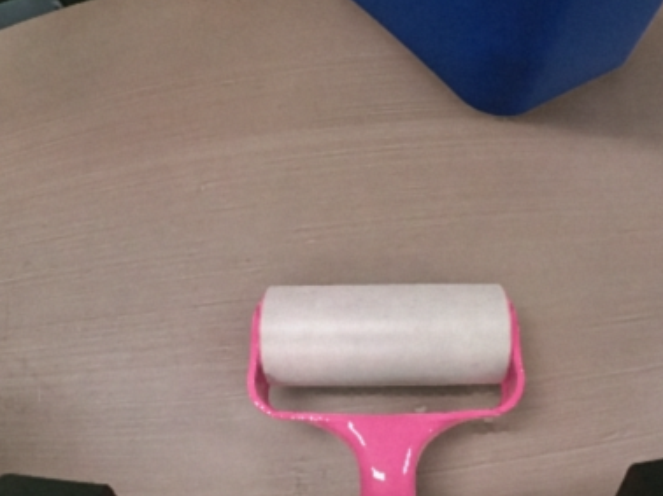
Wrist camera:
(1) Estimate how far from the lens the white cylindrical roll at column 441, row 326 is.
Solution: 185 millimetres
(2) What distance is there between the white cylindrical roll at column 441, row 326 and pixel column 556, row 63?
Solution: 164 millimetres
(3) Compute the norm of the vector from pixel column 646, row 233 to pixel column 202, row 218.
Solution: 247 millimetres
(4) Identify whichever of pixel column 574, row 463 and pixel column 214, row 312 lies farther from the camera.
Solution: Pixel column 214, row 312
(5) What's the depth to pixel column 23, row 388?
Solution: 234 millimetres
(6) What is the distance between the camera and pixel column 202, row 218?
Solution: 266 millimetres
